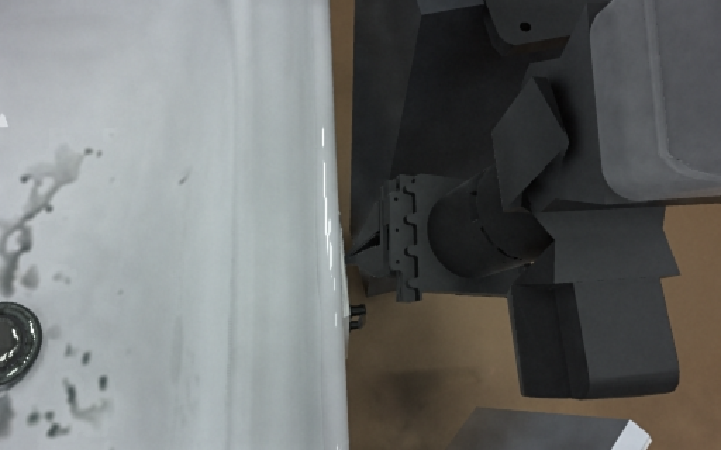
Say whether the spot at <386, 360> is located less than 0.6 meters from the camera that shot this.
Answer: No.
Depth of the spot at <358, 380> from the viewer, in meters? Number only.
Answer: 0.942
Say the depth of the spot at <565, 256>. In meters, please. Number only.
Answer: 0.199
